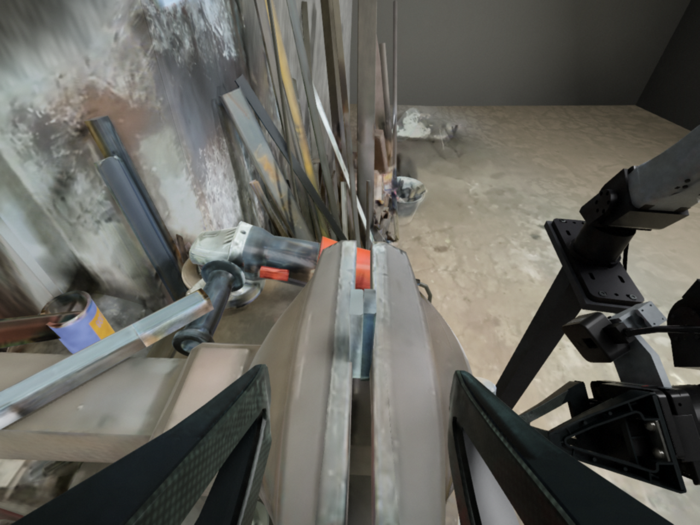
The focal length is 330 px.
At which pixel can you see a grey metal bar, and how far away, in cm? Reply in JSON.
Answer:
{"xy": [28, 390], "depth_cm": 25.3}

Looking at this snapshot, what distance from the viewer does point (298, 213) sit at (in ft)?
2.233

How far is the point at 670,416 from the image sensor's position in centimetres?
24.6

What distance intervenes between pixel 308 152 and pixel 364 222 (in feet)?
1.905

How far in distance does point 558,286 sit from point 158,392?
0.616 m

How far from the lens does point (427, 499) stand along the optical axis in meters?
0.155

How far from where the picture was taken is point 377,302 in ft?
0.771

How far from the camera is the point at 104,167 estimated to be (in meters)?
0.440

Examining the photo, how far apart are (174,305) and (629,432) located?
400 millimetres

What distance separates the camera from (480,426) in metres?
0.071

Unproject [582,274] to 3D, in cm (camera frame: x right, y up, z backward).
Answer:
(34.8, -1.8, -49.6)

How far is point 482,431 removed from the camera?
0.070 m

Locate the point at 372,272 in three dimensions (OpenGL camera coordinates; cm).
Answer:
(1.8, -0.7, -25.8)

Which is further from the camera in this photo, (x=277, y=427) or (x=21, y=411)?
(x=21, y=411)

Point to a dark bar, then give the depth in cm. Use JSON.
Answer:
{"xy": [261, 114], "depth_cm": 58.5}

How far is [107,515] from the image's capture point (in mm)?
44

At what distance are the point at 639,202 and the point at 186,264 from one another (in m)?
0.595

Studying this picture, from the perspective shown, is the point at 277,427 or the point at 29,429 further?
the point at 29,429

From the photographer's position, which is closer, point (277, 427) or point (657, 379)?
point (277, 427)
